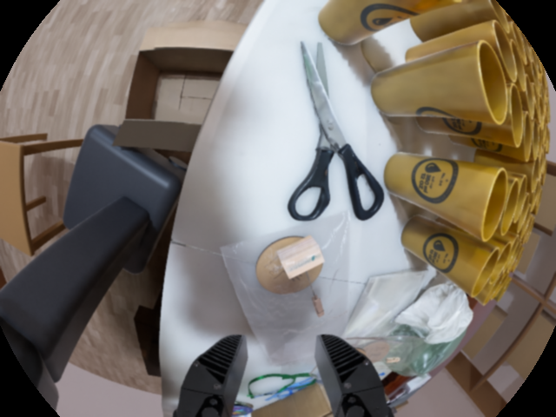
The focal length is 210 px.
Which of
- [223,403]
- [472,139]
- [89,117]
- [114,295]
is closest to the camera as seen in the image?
[223,403]

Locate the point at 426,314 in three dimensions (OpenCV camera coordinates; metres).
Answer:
(0.280, 0.201, 0.286)

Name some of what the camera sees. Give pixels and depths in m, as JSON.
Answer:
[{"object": "black handled scissors", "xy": [326, 115], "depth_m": 0.183}, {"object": "white plastic bag", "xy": [434, 308], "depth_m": 0.278}, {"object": "clear bag", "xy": [312, 301], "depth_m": 0.223}, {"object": "gold cup", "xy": [478, 186], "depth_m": 0.107}]

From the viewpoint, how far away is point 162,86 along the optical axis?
686 millimetres

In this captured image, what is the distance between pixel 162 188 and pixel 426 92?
27.16 inches

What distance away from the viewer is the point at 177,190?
0.636m

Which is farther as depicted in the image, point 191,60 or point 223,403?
point 191,60

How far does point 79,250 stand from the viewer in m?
0.285

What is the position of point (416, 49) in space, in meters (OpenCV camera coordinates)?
(0.167, -0.191, 0.158)

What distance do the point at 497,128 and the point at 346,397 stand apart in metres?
0.244

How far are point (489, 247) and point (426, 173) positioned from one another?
11.8 cm

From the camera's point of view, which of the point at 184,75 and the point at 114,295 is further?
the point at 114,295

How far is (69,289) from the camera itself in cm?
20.7

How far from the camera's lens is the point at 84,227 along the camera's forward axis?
34.0cm

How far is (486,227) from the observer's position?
0.415 ft

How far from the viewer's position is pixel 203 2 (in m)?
0.578

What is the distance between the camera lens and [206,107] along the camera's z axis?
2.505 ft

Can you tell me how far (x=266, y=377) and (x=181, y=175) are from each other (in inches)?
26.26
